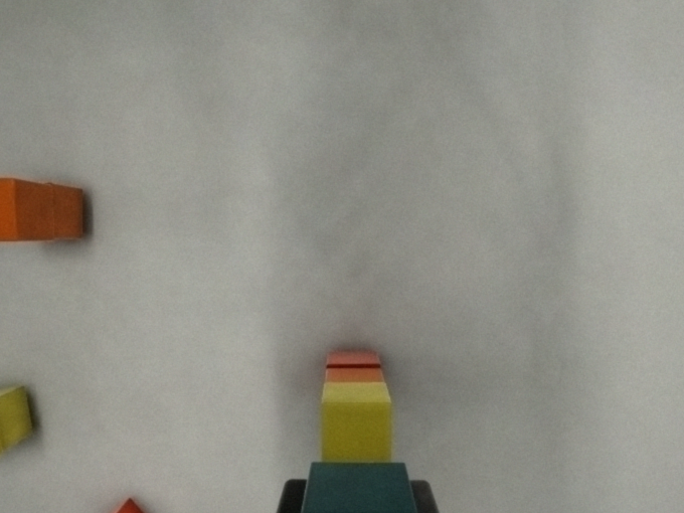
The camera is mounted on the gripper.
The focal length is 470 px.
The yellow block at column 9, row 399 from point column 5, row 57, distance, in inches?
I get 6.7 inches.
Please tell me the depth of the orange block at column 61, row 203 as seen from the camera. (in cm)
22.7 centimetres or so.
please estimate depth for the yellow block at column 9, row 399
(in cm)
Estimated at 23.7 centimetres.
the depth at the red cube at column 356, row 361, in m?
About 0.227 metres.
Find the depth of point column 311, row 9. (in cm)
Its depth is about 24.2 centimetres.
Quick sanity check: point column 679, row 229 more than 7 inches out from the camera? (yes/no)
Yes
